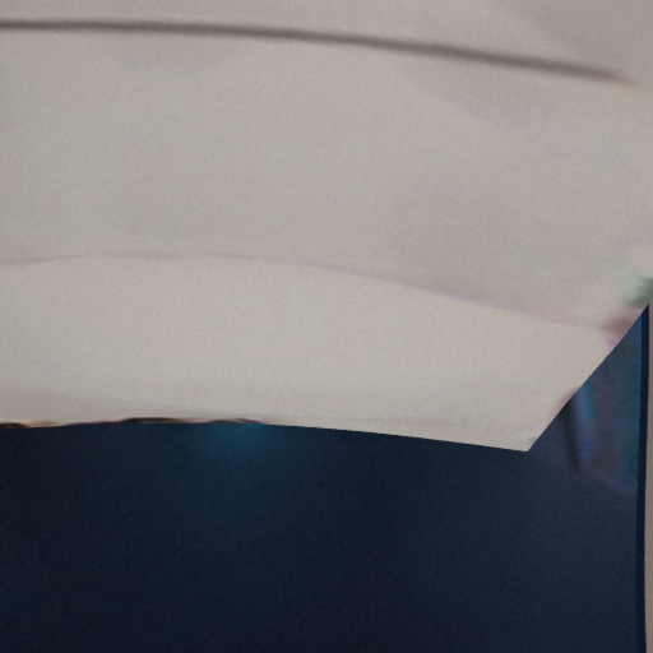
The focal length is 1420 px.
How far is the spot at [74, 469] to the spot at [547, 615]?
Options: 0.373 m | 0.196 m
Answer: 0.196 m
What's the depth to the spot at [74, 469]?
Options: 0.568 m | 0.276 m | 0.134 m
Answer: 0.568 m
Less than 1.1 m between the lens and the spot at [404, 449]?
Options: No | Yes
Answer: Yes
Checking: how far is the spot at [35, 639] from the spot at [144, 514]?
Options: 0.273 m | 0.132 m | 0.567 m | 0.063 m
Answer: 0.063 m
What's the camera's distance to the spot at [28, 629]?
Options: 0.105 m | 0.313 m | 0.539 m | 0.182 m
Answer: 0.539 m
Say the depth of the spot at [35, 639].
Options: 0.537 m | 0.161 m | 0.294 m
Answer: 0.537 m
depth from camera for the spot at [547, 615]
Options: 0.549 m | 0.325 m
Answer: 0.549 m
